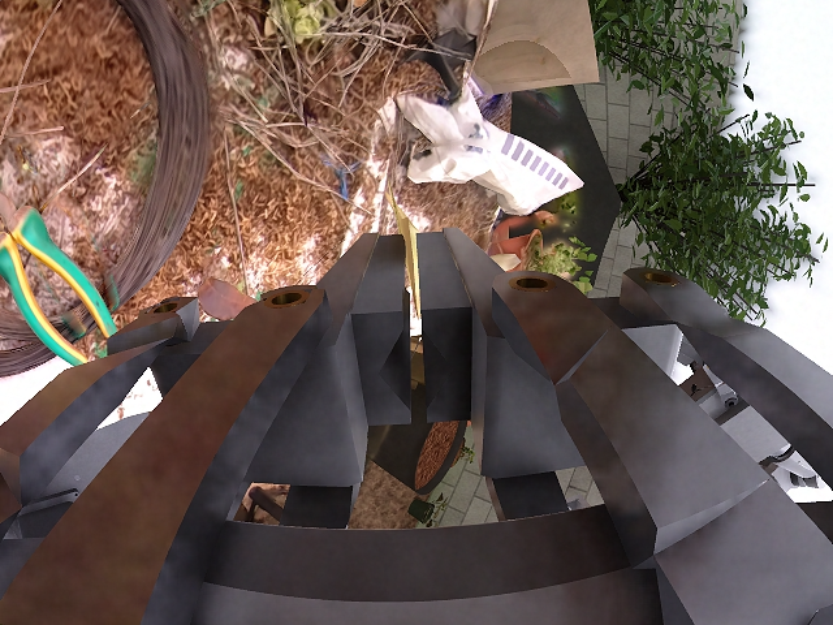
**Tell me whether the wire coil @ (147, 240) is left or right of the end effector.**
left

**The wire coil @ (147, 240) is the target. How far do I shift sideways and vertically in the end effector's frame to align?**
20.0cm left, then 1.2cm down.

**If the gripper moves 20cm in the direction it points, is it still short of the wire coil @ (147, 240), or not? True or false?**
False.

